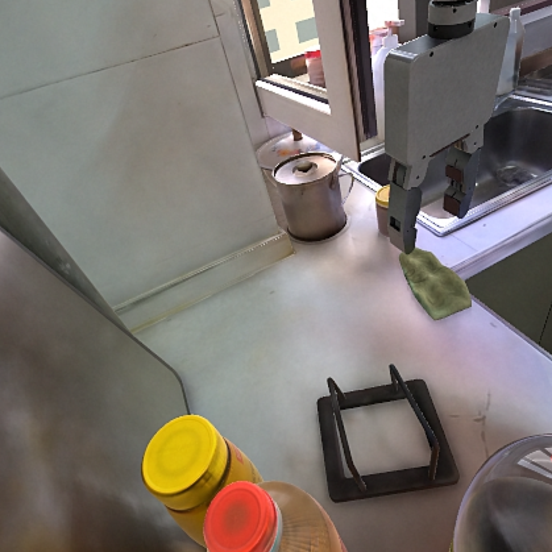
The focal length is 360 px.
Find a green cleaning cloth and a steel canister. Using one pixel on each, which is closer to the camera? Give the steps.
Green cleaning cloth: pixel (428, 274), depth ≈ 61.3 cm
Steel canister: pixel (319, 195), depth ≈ 70.4 cm
Comparison: 61.3 < 70.4
Closer to the camera: green cleaning cloth
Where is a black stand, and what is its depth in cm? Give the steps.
Location: (376, 484)
Edges: (321, 440), (439, 421)
Span in pixels = √((439 - 321)² + (440 - 421)²) = 120 px
Real span ≈ 14.3 cm
Distance = focal length · real span / span in pixels = 360 · 14.3 / 120 = 42.9 cm
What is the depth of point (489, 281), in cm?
75.3
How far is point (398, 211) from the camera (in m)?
0.510
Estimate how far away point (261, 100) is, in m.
0.920
